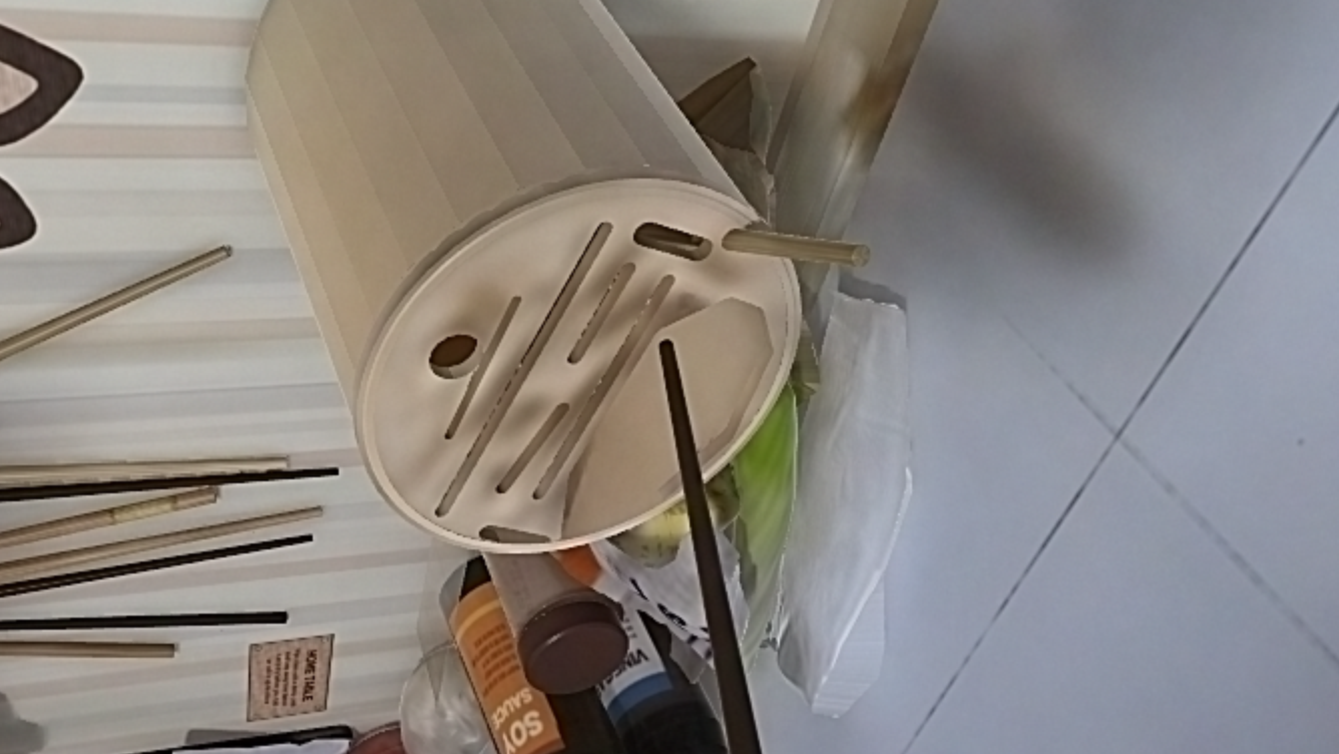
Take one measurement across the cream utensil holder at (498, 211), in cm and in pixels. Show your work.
Actual span ≈ 13.9 cm
Opposite edges: (327, 350), (668, 94)
Span in pixels = √((668 - 327)² + (350 - 94)²) = 426 px
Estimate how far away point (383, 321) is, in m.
0.35
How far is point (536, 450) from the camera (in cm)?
41.1
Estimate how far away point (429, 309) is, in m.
0.35
